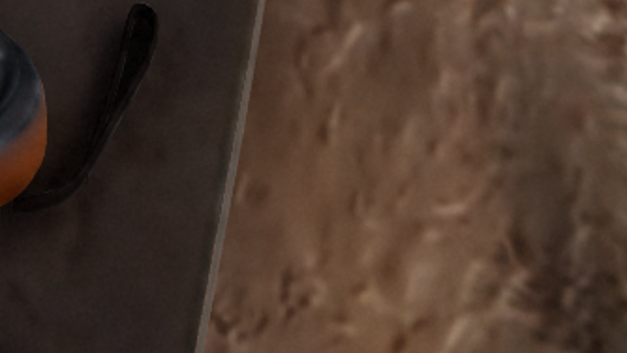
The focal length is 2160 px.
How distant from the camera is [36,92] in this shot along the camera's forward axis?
1.933ft

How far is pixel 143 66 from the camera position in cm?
62.8

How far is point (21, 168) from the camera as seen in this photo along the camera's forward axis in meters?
0.59

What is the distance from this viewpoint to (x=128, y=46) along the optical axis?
0.64 m

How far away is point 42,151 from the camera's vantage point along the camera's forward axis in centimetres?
60.1

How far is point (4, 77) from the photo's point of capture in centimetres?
58.7

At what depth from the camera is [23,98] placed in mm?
586
